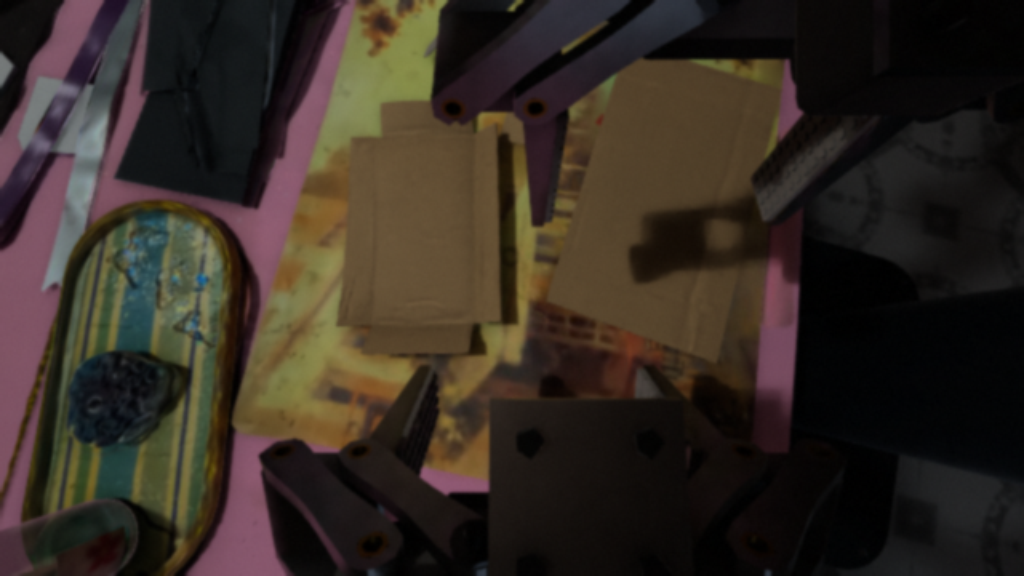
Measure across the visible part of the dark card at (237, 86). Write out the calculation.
True size ≈ 4.8 cm
Opposite edges: (200, 85), (265, 88)
Size in pixels = √((265 - 200)² + (88 - 85)²) = 65 px
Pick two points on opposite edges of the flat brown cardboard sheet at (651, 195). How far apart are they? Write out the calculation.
True size ≈ 11.7 cm
Opposite edges: (585, 175), (748, 225)
Size in pixels = √((748 - 585)² + (225 - 175)²) = 170 px
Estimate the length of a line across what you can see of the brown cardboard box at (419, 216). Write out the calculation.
True size ≈ 17.4 cm
Opposite edges: (419, 101), (419, 353)
Size in pixels = 353 - 101 = 252 px
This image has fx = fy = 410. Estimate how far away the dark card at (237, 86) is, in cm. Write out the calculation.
Depth = focal length · true size / size in pixels = 410 · 4.8 / 65 = 30.3 cm
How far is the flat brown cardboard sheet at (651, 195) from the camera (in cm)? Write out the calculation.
Depth = focal length · true size / size in pixels = 410 · 11.7 / 170 = 28.2 cm
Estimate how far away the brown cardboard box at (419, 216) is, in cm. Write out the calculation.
Depth = focal length · true size / size in pixels = 410 · 17.4 / 252 = 28.3 cm
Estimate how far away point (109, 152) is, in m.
0.295
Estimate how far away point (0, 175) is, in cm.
29.2
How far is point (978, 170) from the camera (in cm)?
103.5
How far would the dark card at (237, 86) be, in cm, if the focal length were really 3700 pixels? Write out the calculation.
Depth = focal length · true size / size in pixels = 3700 · 4.8 / 65 = 273.2 cm
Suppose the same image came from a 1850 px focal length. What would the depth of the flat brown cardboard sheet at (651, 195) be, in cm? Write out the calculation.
Depth = focal length · true size / size in pixels = 1850 · 11.7 / 170 = 127.3 cm
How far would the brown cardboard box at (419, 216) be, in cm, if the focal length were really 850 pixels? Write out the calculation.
Depth = focal length · true size / size in pixels = 850 · 17.4 / 252 = 58.7 cm
